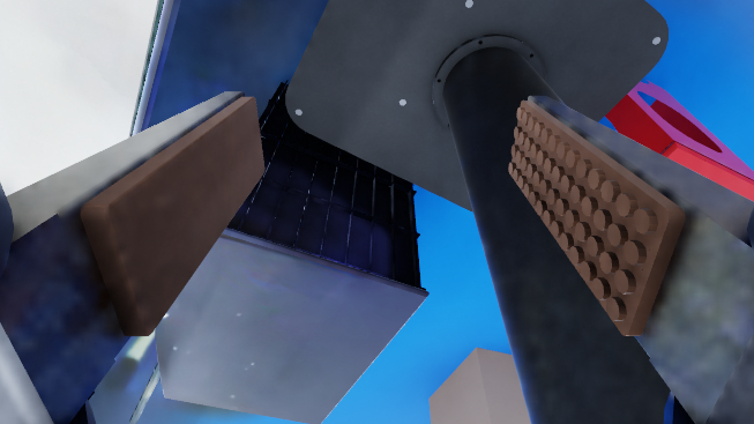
end effector tip to pixel column 109, row 99 distance:
10.6 inches
fingertips to pixel column 584, row 326:
8.1 inches
pixel column 51, row 29 left/right of gripper:
left
pixel column 51, row 29 above/below tool axis (wrist cam):
0.5 inches up
fingertip plane to pixel column 51, row 29:
6.5 inches
